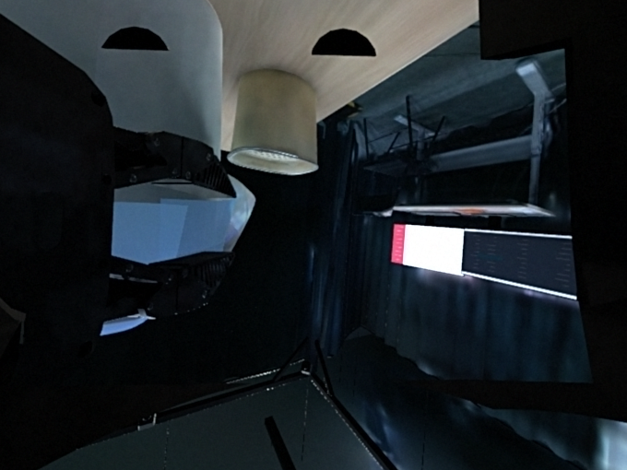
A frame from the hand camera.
Input: What is the projected distance from the fingertips to the perforated beige container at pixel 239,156 along the approach direction? Tell me briefly.
Output: 22.5 cm ahead.
Input: am i left of the beige strainer bucket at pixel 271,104
Output: yes
Input: How should I move — left/right, up/down — so the gripper aims at the spot at pixel 270,147? Tell me briefly.
Output: Shift 1.1 cm to the right and 11.3 cm up.
Input: Report the depth value at the beige strainer bucket. Tell me briefly.
Output: Somewhere near 34.0 cm.
Input: How far in front of the tool tip does the spot at pixel 267,137 sit along the tool axis, ignoring sideways offset? Tell me briefly.
Output: That'd be 12.9 cm.
